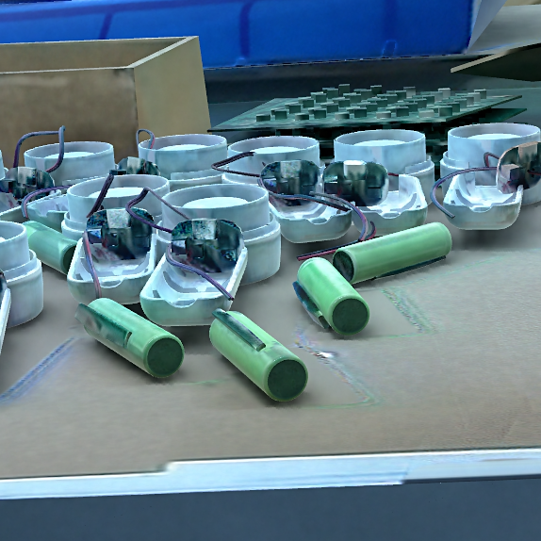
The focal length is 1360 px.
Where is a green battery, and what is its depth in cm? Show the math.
Pixel: (258, 358)
Edges: (242, 371), (270, 336)
Apparent size = sqrt((270 - 242)^2 + (371 - 336)^2) = 45 px
True size: about 1.3 cm
Distance from the camera = focal length * true size / apparent size = 1360 * 1.3 / 45 = 39.3 cm
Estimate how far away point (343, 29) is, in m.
1.15
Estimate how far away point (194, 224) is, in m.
0.48
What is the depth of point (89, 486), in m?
0.34
